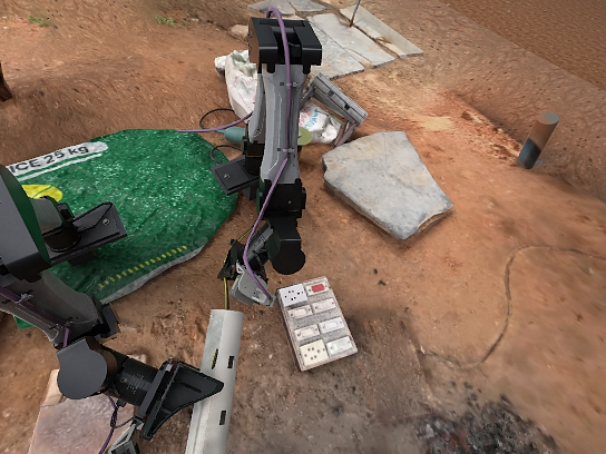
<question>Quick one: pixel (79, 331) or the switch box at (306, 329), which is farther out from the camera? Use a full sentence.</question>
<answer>In this photo, of the switch box at (306, 329) and pixel (79, 331), the more distant one is the switch box at (306, 329).</answer>
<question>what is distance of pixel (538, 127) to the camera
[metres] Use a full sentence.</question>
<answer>From where the picture was taken, pixel (538, 127) is about 1.111 meters away.</answer>
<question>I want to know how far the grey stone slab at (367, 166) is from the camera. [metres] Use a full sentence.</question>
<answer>The estimated depth of the grey stone slab at (367, 166) from the camera is 1.038 meters.</answer>
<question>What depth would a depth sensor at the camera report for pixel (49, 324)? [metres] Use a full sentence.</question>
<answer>From where the picture was taken, pixel (49, 324) is about 0.353 meters away.</answer>
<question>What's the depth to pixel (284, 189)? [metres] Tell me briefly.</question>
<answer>The camera sees pixel (284, 189) at a depth of 0.510 meters.</answer>
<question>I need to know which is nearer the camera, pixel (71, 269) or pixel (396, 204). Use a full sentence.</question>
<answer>Comparing pixel (71, 269) with pixel (396, 204), the nearer to the camera is pixel (71, 269).</answer>
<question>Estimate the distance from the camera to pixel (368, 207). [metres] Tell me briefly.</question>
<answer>The depth at pixel (368, 207) is 0.922 meters.</answer>
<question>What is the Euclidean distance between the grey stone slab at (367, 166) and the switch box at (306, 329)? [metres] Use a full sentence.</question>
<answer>In the real scene, the grey stone slab at (367, 166) and the switch box at (306, 329) are separated by 0.593 meters, point to point.</answer>
